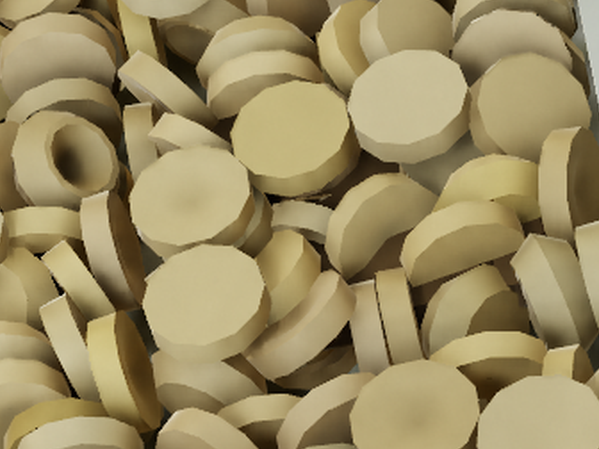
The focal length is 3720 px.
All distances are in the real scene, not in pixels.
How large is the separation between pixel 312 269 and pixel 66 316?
0.07m

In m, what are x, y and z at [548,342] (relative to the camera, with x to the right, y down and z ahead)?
(0.074, 0.035, 1.100)

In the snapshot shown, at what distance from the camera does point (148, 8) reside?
46.70 inches

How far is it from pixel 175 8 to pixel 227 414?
6.18 inches

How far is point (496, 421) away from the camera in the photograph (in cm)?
105.5

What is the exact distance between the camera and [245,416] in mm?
1087

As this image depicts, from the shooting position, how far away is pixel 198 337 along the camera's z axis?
1.10m

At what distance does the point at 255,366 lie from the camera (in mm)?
1103

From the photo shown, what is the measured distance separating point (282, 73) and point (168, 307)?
93 millimetres

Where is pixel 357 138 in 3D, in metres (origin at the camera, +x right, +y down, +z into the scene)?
(0.018, -0.027, 1.145)

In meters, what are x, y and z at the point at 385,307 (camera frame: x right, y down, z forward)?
(0.026, 0.025, 1.102)

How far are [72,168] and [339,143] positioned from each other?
0.09 meters

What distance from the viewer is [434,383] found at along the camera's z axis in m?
1.07

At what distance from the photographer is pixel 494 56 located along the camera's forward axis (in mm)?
1151

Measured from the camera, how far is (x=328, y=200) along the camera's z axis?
3.747ft

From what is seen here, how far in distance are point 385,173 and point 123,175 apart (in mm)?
91

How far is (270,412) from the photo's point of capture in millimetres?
1087
